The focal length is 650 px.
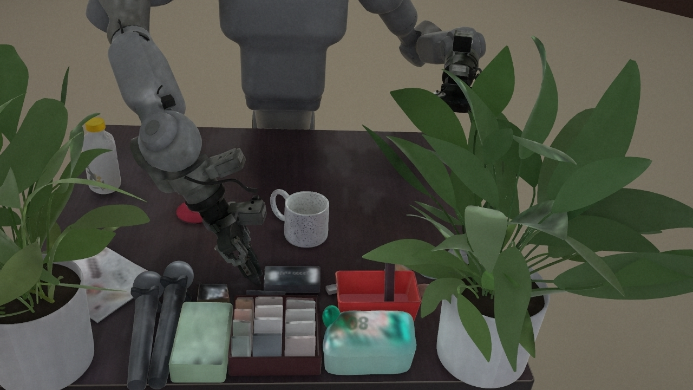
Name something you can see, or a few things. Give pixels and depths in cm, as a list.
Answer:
- potted plant [56,301]: 95.7 cm
- grey handheld microphone [148,287]: 113.8 cm
- white speckled mug [300,226]: 130.6 cm

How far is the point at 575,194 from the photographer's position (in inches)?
31.20

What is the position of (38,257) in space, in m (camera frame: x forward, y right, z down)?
(0.687, -0.324, 0.066)

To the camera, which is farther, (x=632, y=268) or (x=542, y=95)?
(x=542, y=95)

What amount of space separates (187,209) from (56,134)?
2.165ft

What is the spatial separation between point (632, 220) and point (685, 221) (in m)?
0.07

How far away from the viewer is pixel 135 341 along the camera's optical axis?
105.1 cm

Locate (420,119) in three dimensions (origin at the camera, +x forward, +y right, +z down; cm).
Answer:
(100.5, 11.5, -11.5)

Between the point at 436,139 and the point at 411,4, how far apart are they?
2.822 feet

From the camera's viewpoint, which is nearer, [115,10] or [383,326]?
[383,326]

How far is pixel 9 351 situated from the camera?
0.93 m

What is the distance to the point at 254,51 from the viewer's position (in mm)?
1574

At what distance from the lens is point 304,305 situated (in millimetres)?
1097

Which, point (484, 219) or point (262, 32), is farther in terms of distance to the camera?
point (262, 32)

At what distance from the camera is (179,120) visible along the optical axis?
1.02 meters

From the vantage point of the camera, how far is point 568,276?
2.810ft

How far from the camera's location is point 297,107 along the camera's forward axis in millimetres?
1717

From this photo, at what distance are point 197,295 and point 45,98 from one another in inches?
19.15
